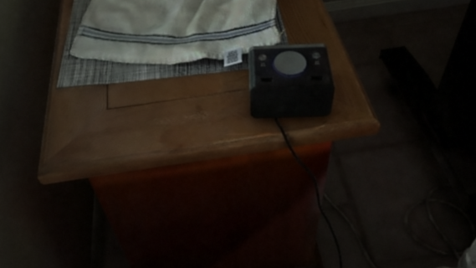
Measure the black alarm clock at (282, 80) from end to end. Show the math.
Real size ≈ 9.8 cm
Edge pixels: (249, 82), (333, 79)
Apparent size = √((333 − 249)² + (82 − 79)²) = 84 px
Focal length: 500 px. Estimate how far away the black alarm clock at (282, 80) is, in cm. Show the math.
Depth = focal length × real size / apparent size = 500 × 9.8 / 84 = 58.3 cm
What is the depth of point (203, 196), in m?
0.761
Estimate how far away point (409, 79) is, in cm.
128.6
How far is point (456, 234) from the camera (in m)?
1.146
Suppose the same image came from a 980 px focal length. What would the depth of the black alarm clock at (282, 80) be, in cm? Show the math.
Depth = focal length × real size / apparent size = 980 × 9.8 / 84 = 114.3 cm
